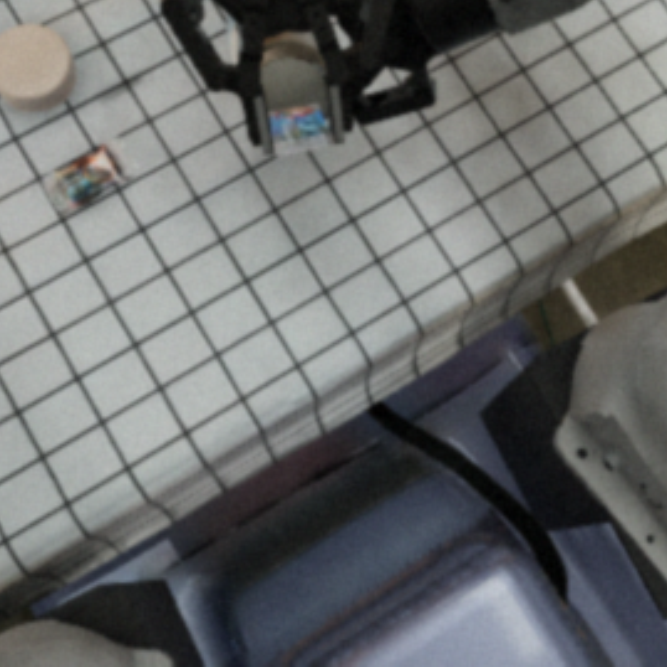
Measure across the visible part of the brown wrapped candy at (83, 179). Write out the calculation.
Actual span ~ 6.5 cm
Endpoints: (50, 198), (126, 156)
Span in pixels = sqrt((126 - 50)**2 + (198 - 156)**2) = 87 px
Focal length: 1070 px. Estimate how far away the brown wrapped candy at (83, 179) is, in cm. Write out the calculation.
Depth = focal length * actual span / span in pixels = 1070 * 6.5 / 87 = 79.9 cm
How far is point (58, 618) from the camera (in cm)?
74.3
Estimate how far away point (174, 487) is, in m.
0.787
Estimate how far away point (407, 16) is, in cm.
71.5
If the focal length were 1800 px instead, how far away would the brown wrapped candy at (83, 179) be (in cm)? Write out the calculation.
Depth = focal length * actual span / span in pixels = 1800 * 6.5 / 87 = 134.5 cm
